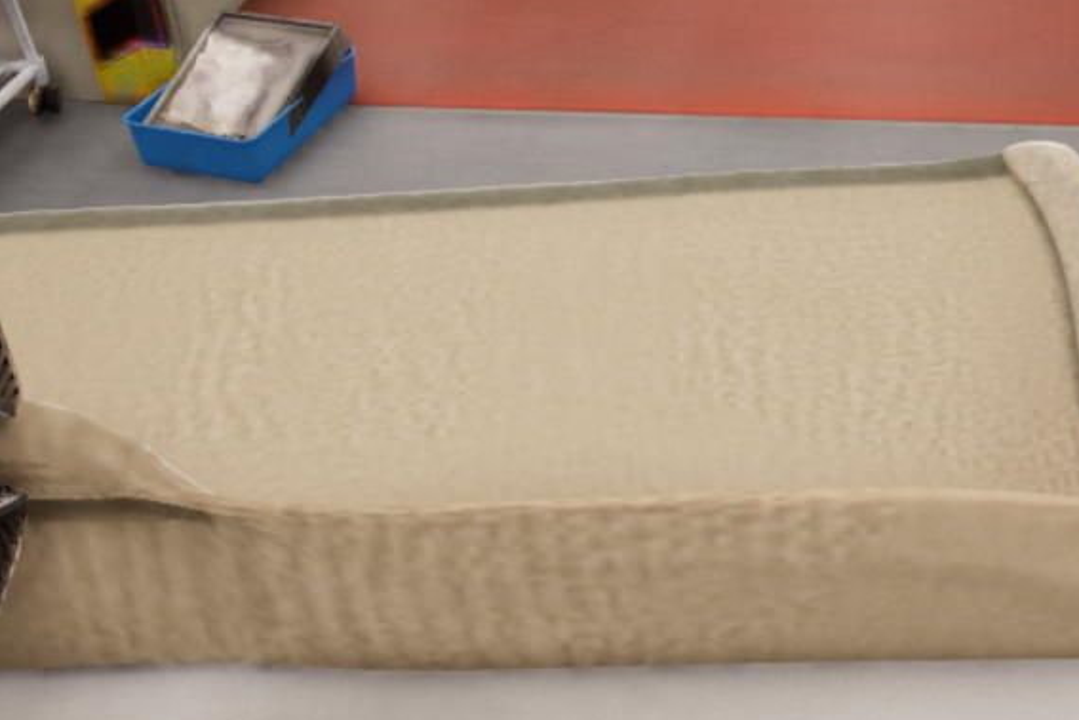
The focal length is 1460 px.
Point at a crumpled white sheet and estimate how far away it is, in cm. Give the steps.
Location: (221, 79)
Endpoints: (196, 61), (262, 101)
Apparent size = sqrt((262 - 196)**2 + (101 - 61)**2) = 77 px
Real size ~ 10.6 cm
Depth = focal length * real size / apparent size = 1460 * 10.6 / 77 = 201.0 cm
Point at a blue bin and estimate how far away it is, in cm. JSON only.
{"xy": [193, 145], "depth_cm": 194.4}
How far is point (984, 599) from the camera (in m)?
0.206
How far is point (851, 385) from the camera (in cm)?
26.6
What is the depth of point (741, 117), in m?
2.007
